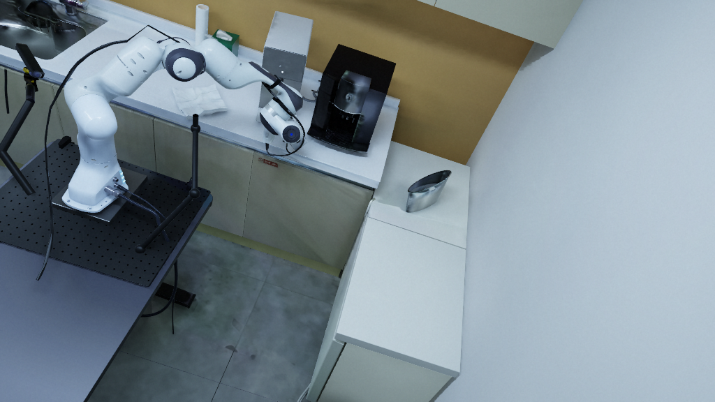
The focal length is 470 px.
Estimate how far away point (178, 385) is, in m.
2.107
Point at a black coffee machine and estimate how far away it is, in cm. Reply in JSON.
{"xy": [352, 91], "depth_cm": 195.1}
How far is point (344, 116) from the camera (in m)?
2.157
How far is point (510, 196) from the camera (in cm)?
178.7
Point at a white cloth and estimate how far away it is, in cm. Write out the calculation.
Position in the image: (212, 102)
Endpoints: (177, 104), (219, 94)
Size in pixels = sqrt((219 - 177)**2 + (104 - 94)**2) = 43 px
True size ~ 19.6 cm
Depth = focal length * true size / size in pixels = 470 * 19.6 / 43 = 214.2 cm
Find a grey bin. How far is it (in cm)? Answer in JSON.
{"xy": [432, 192], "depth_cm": 214.8}
